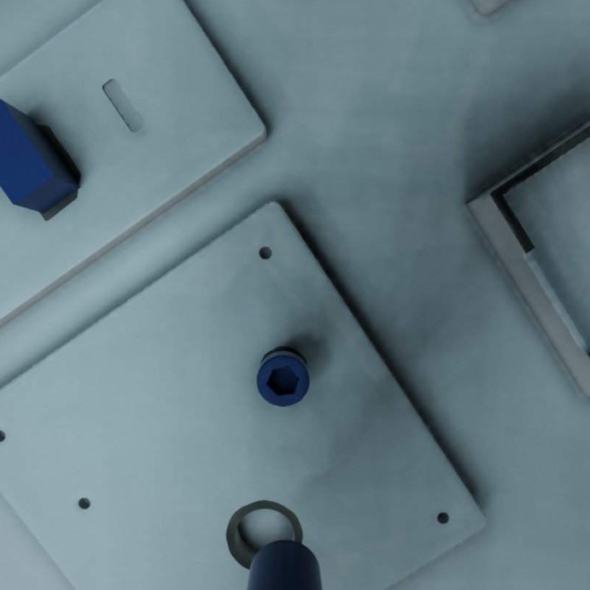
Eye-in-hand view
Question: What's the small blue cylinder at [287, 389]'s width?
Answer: 0.5 inches.

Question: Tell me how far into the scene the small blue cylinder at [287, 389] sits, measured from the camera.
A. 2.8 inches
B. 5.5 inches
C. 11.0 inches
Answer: B

